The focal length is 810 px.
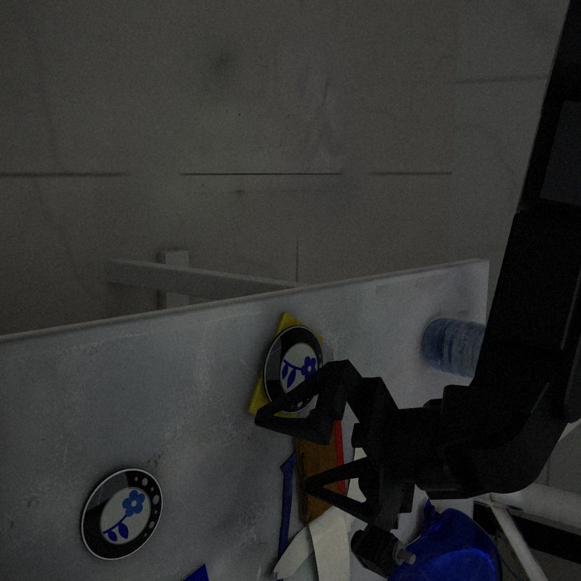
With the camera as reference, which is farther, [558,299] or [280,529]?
[280,529]

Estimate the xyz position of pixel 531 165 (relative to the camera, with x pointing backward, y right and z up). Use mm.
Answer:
(-613, 182, 95)

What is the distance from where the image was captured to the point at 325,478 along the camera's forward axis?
0.711 metres

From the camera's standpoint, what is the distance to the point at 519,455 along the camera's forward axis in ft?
1.897

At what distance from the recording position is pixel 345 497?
69.0cm

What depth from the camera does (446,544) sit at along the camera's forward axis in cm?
96.9

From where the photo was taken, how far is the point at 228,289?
1279 mm

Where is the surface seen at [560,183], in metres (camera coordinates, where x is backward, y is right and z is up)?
(-0.594, 0.198, 0.079)

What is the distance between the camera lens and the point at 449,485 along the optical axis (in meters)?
0.601

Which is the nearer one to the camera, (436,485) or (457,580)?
(436,485)

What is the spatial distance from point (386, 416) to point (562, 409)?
0.130 metres

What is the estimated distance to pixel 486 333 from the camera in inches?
25.16

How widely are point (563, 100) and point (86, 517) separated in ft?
1.577

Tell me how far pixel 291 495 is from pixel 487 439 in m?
0.282

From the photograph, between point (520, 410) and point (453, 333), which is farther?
point (453, 333)

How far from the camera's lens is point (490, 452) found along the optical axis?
0.571 m

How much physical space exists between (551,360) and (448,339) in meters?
0.336
